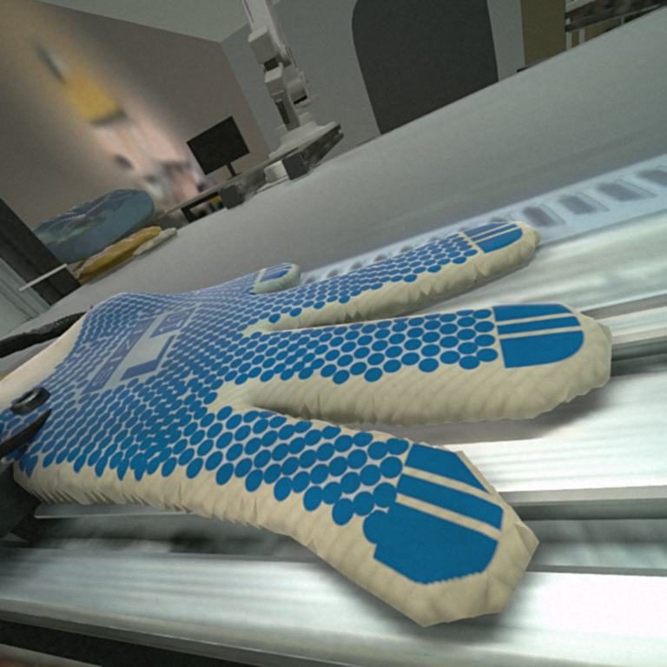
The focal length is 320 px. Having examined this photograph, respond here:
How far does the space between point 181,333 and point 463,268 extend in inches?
3.64

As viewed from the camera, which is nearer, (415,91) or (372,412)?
(372,412)

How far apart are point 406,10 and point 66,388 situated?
5.189 feet

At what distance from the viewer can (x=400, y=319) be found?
0.080 metres

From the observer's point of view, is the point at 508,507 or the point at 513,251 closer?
the point at 508,507

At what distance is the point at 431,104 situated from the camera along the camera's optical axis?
1.248 metres

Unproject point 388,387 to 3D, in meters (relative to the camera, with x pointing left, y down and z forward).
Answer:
(-0.011, 0.011, 0.064)

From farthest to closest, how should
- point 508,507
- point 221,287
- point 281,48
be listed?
point 281,48 > point 221,287 > point 508,507

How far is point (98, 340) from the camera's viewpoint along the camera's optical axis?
0.129 metres

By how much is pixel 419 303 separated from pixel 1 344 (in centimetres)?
17.4

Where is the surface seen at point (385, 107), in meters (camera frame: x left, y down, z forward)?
(-0.202, -0.884, 1.268)

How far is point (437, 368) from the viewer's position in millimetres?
62

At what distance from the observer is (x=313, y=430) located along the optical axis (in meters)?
0.062

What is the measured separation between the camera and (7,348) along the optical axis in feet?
0.683

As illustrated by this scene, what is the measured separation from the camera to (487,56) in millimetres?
1168

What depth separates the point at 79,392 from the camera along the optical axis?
3.96 inches

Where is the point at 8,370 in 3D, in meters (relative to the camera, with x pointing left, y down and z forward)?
(0.230, 0.026, 0.229)

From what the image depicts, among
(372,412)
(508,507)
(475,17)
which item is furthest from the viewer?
(475,17)

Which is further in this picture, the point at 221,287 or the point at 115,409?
the point at 221,287

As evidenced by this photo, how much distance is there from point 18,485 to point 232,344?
66mm

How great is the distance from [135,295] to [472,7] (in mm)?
1573

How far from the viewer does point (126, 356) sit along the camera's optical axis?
0.110 m

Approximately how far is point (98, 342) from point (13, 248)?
489 millimetres
